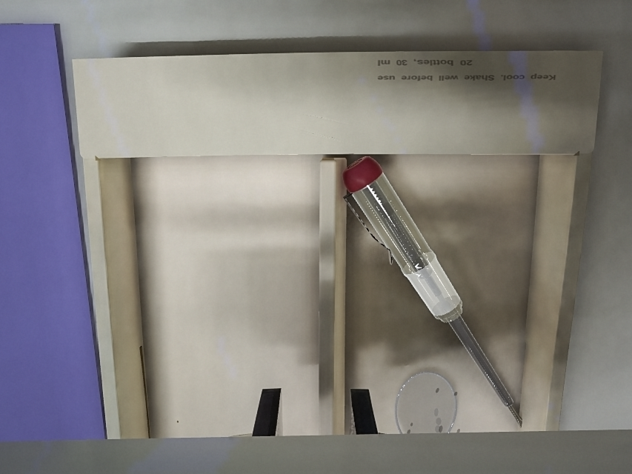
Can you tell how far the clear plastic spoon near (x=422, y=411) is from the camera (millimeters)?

I'd say 231 mm.

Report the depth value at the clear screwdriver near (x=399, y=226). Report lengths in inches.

7.9 in or so.

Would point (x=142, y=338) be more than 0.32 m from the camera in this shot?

no

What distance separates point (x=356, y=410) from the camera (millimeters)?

Maybe 176 mm.

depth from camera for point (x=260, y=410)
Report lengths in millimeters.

Looks like 176 mm.

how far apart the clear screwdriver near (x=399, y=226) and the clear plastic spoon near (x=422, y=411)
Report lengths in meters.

About 0.088 m apart.

